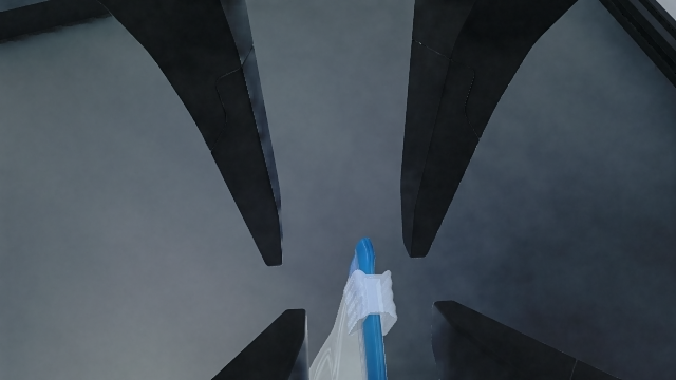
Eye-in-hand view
Who's farther from the camera here, pixel 489,262 or the clear resealable bag @ 361,323? -> pixel 489,262
Camera-to-pixel 586,316 range? -> 29.0 centimeters
How far into the scene is pixel 473,21, counting from the camera? -> 10.1 centimeters
Along the viewing direction, how far away is pixel 524,77? -> 38.5 centimeters
From the camera, how far is pixel 125,107? -> 36.8 centimeters
Given 64 centimeters, is pixel 126,211 nearer the camera than that? Reply YES or NO. -> YES
how far away is the clear resealable bag @ 361,323 from pixel 489,262 -> 19.3 centimeters
How far from pixel 524,77 is pixel 473,21? -> 30.7 centimeters
